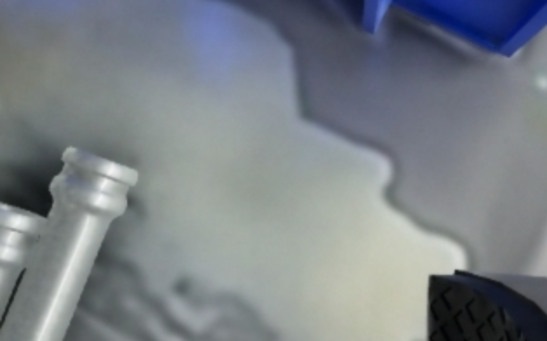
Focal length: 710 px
Measured from the camera, the surface at 375,228 is 146 mm away.
The surface at 11,80 lies at roughly 157 mm from the camera.
The camera sees the surface at 147,202 at a depth of 151 mm.
The distance between the lens and the surface at 298,289 is 146 mm.
